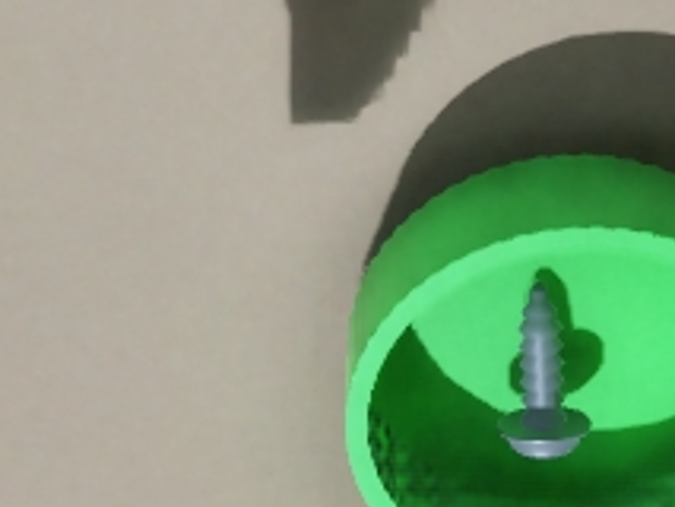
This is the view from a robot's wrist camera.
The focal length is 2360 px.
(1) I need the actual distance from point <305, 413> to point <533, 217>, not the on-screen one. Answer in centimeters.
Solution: 3.0 cm
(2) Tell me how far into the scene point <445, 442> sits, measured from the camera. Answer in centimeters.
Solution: 18.2 cm
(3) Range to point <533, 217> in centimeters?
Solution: 16.2 cm
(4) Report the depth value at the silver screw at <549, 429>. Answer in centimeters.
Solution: 17.4 cm
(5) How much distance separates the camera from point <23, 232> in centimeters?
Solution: 17.4 cm
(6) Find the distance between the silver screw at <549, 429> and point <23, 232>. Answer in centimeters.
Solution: 4.1 cm
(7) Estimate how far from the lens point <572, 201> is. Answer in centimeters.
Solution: 16.3 cm
